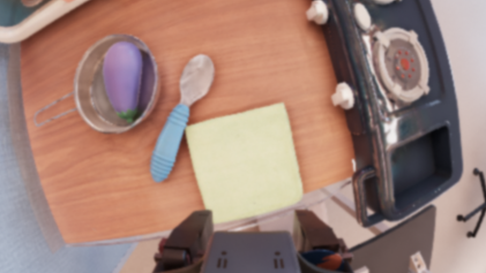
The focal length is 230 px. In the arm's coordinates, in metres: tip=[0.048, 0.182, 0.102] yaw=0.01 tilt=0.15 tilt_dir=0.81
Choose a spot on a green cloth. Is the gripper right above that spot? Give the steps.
Green cloth: at (244, 182)
Going straight down, the gripper lands at: (244, 185)
Gap right in the image ≈ 0.000 m
Gap up in the image ≈ 0.003 m
Image right, in the arm's axes = (cos(yaw), sin(yaw)) = (cos(0.01), sin(0.01)) = (1.000, 0.010)
Image up, in the arm's axes = (-sin(yaw), cos(yaw)) = (-0.010, 1.000)
Move = gap right * image right + gap up * image up = 0.000 * (1.000, 0.010) + 0.003 * (-0.010, 1.000) = (0.000, 0.003) m
New position = tip + move = (0.048, 0.182) + (0.000, 0.003) = (0.048, 0.185) m
Distance to move = sqrt(0.000^2 + 0.003^2) = 0.003 m
Lined up (within 0.02 m)? 0.003 < 0.02, so yes
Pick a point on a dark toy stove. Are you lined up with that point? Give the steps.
Dark toy stove: at (420, 138)
Going straight down, the gripper lands at: (244, 185)
Gap right in the image ≈ 0.223 m
Gap up in the image ≈ 0.044 m
Image right, in the arm's axes = (cos(yaw), sin(yaw)) = (cos(0.01), sin(0.01)) = (1.000, 0.010)
Image up, in the arm's axes = (-sin(yaw), cos(yaw)) = (-0.010, 1.000)
Move = gap right * image right + gap up * image up = 0.223 * (1.000, 0.010) + 0.044 * (-0.010, 1.000) = (0.223, 0.046) m
New position = tip + move = (0.048, 0.182) + (0.223, 0.046) = (0.271, 0.228) m
Distance to move = sqrt(0.223^2 + 0.046^2) = 0.228 m
Lined up (within 0.02 m)? 0.228 >= 0.02, so no
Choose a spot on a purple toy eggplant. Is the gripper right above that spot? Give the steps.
Purple toy eggplant: at (120, 62)
Going straight down, the gripper lands at: (244, 185)
Gap right in the image ≈ -0.113 m
Gap up in the image ≈ 0.119 m
Image right, in the arm's axes = (cos(yaw), sin(yaw)) = (cos(0.01), sin(0.01)) = (1.000, 0.010)
Image up, in the arm's axes = (-sin(yaw), cos(yaw)) = (-0.010, 1.000)
Move = gap right * image right + gap up * image up = -0.113 * (1.000, 0.010) + 0.119 * (-0.010, 1.000) = (-0.114, 0.118) m
New position = tip + move = (0.048, 0.182) + (-0.114, 0.118) = (-0.066, 0.300) m
Distance to move = sqrt((-0.114)^2 + 0.118^2) = 0.164 m
Lined up (within 0.02 m)? 0.164 >= 0.02, so no
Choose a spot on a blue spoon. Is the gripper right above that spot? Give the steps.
Blue spoon: at (197, 68)
Going straight down, the gripper lands at: (244, 185)
Gap right in the image ≈ -0.045 m
Gap up in the image ≈ 0.117 m
Image right, in the arm's axes = (cos(yaw), sin(yaw)) = (cos(0.01), sin(0.01)) = (1.000, 0.010)
Image up, in the arm's axes = (-sin(yaw), cos(yaw)) = (-0.010, 1.000)
Move = gap right * image right + gap up * image up = -0.045 * (1.000, 0.010) + 0.117 * (-0.010, 1.000) = (-0.046, 0.117) m
New position = tip + move = (0.048, 0.182) + (-0.046, 0.117) = (0.002, 0.299) m
Distance to move = sqrt((-0.046)^2 + 0.117^2) = 0.126 m
Lined up (within 0.02 m)? 0.126 >= 0.02, so no
